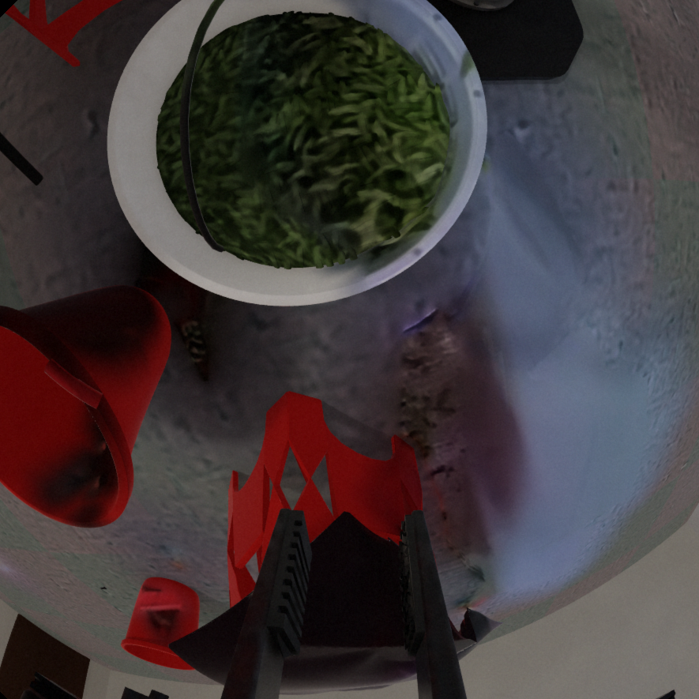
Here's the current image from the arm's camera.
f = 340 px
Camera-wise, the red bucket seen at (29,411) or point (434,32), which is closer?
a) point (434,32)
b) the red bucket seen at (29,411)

a

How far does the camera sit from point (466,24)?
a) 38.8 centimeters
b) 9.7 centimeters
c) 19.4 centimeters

a

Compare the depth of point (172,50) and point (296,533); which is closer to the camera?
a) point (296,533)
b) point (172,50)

a

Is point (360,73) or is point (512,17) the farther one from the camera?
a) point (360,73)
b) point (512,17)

b

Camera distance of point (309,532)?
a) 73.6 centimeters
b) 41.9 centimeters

b

